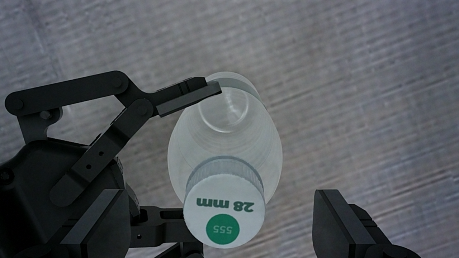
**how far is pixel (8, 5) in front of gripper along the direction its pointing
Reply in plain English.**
I'd say 9.1 in.

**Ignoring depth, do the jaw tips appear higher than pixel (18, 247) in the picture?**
Yes.

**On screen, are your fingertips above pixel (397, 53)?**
No.

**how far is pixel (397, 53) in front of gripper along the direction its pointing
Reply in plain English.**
I'd say 9.2 in.

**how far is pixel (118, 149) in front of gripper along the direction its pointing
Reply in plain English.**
I'd say 2.7 in.

